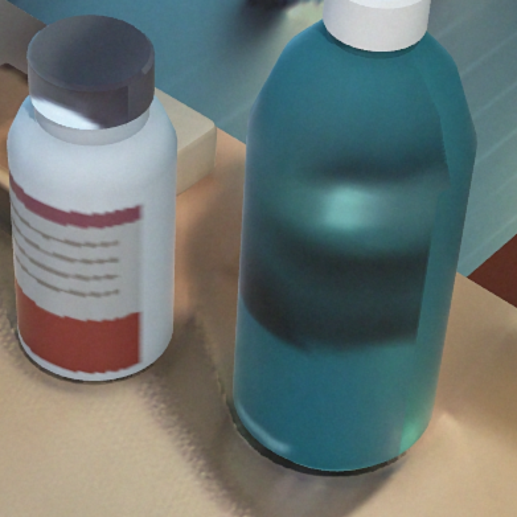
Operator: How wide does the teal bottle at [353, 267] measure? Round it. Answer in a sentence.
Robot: The estimated width of the teal bottle at [353, 267] is 7 centimetres.
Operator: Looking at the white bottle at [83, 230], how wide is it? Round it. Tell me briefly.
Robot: Width-wise, the white bottle at [83, 230] comes in at 6 centimetres.
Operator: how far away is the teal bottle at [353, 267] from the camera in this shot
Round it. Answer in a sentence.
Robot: The picture puts the teal bottle at [353, 267] at a depth of 60 centimetres.
